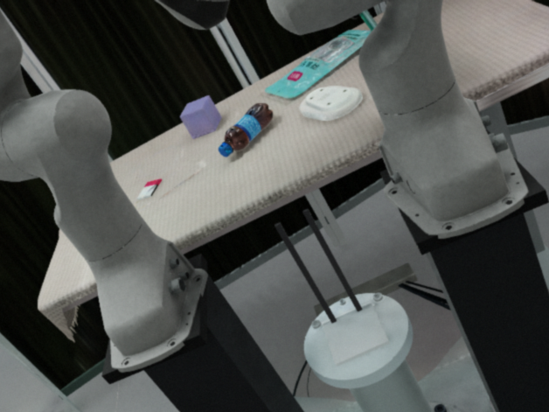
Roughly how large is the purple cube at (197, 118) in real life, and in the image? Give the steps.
Real span ≈ 9.5 cm
Edge pixels: (185, 126), (216, 108)
Apparent span = √((216 - 185)² + (126 - 108)²) = 36 px
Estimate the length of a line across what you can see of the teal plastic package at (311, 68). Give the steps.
Real span ≈ 26.9 cm
Edge pixels: (277, 95), (363, 30)
Apparent span = √((363 - 277)² + (95 - 30)²) = 108 px
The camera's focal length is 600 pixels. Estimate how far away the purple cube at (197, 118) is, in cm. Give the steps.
Depth = focal length · real span / apparent span = 600 · 9.5 / 36 = 158.3 cm
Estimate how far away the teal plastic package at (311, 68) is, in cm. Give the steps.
Depth = focal length · real span / apparent span = 600 · 26.9 / 108 = 149.4 cm
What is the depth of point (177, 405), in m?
1.050
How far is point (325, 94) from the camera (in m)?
1.280
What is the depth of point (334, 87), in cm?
128.3
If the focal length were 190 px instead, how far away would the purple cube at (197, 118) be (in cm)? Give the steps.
Depth = focal length · real span / apparent span = 190 · 9.5 / 36 = 50.1 cm
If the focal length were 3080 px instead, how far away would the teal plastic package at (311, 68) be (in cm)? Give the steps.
Depth = focal length · real span / apparent span = 3080 · 26.9 / 108 = 767.1 cm
